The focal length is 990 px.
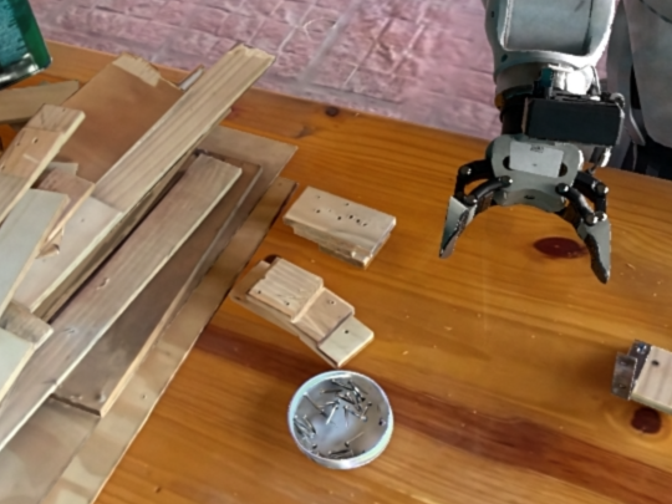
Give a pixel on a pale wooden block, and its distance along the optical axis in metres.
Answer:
[316, 205], 1.003 metres

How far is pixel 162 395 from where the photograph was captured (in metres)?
0.913

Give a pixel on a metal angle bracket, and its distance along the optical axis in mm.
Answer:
(620, 380), 835 mm

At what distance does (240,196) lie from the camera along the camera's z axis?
41.06 inches

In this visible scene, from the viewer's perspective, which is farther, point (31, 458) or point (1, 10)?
point (1, 10)

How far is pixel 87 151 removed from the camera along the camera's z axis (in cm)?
105.4

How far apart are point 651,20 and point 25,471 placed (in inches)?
29.41

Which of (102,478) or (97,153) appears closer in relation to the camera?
(102,478)

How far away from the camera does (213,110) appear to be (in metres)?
1.083

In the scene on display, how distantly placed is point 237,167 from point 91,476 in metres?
0.364

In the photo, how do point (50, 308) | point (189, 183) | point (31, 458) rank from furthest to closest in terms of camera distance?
point (189, 183), point (50, 308), point (31, 458)

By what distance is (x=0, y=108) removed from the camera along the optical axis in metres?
1.170

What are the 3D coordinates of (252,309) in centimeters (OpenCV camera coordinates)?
(-8.2, 5.5, 96.0)

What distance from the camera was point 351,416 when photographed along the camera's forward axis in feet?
2.879

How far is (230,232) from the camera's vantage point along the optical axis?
3.358 feet

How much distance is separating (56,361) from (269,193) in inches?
11.40

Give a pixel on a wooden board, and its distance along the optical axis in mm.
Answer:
[34, 286], 937 mm

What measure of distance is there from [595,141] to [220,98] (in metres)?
0.490

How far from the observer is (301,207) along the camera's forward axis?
1.004m

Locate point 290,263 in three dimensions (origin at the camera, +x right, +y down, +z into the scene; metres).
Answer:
(-0.045, 0.011, 0.958)
